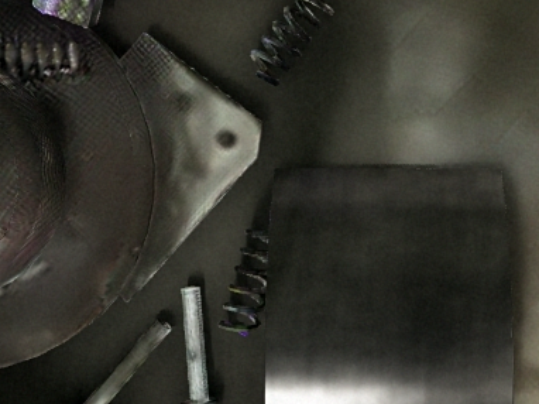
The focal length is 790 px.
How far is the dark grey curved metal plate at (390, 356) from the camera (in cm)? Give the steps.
True size ≈ 6.3 cm
Edge pixels: (264, 365), (513, 365)
Apparent size = 513 - 264 = 249 px
Depth = focal length · true size / apparent size = 790 · 6.3 / 249 = 20.0 cm
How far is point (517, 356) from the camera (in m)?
0.23
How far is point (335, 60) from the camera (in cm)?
22.2
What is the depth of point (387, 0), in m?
0.22
